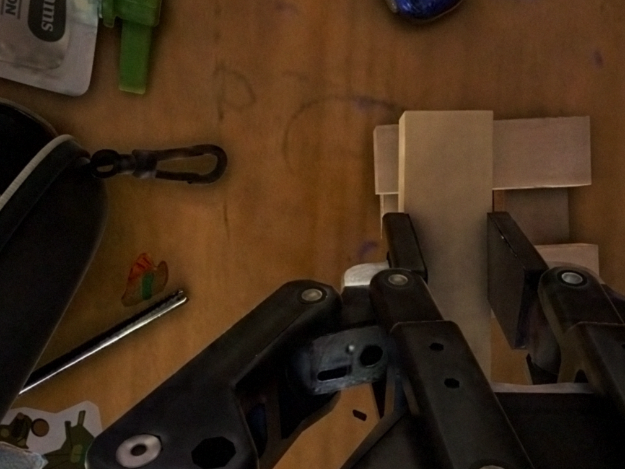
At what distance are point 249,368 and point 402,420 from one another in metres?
0.026

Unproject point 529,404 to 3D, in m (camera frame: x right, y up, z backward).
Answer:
(0.034, -0.027, -0.092)

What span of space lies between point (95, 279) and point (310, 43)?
132mm

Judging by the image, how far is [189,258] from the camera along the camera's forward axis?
24.3 cm

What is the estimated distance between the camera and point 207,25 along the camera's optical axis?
0.785ft

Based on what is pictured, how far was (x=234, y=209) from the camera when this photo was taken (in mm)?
241

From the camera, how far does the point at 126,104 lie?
241 mm

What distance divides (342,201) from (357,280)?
4.27 inches

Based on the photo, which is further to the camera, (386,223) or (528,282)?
(386,223)

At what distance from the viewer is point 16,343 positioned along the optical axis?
18.0 cm

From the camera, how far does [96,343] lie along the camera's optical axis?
0.235 metres

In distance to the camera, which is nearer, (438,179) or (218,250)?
(438,179)

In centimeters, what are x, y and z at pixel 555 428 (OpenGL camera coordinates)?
(3.6, -2.9, -8.7)

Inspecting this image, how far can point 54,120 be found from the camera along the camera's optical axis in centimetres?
24.2

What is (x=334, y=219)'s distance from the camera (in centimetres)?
24.0

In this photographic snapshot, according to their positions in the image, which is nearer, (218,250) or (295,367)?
(295,367)

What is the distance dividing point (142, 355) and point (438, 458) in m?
0.193
